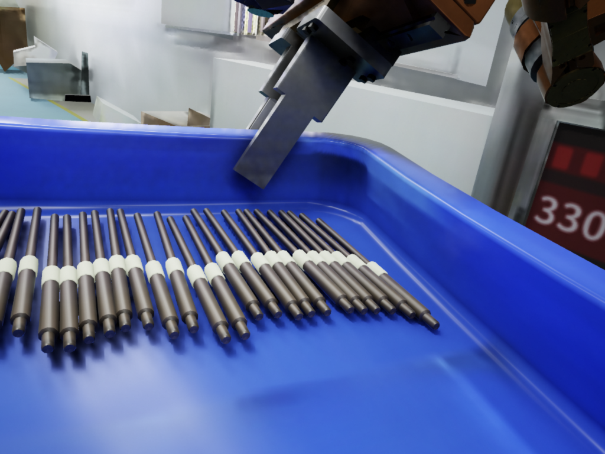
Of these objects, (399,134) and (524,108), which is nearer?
(524,108)

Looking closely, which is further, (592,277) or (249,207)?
(249,207)

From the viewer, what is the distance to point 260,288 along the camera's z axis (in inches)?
5.92

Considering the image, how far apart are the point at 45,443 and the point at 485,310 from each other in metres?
0.119

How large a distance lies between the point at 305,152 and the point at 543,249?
0.128 meters

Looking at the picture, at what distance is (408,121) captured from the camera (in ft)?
6.618

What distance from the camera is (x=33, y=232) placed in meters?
0.169

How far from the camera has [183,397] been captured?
11.2 cm

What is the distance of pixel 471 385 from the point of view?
12.6 centimetres

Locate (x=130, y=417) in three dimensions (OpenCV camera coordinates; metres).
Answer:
(-0.038, 0.042, 0.105)

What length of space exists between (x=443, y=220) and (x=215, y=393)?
88 millimetres

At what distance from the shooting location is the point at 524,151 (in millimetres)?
1598

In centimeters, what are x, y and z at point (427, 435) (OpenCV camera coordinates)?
(2.9, 4.8, 10.8)

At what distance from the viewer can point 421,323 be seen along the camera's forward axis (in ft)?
0.499

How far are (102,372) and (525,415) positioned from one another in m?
0.106

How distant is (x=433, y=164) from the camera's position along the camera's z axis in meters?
1.955

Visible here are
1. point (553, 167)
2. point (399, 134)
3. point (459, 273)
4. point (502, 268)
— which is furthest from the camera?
point (399, 134)
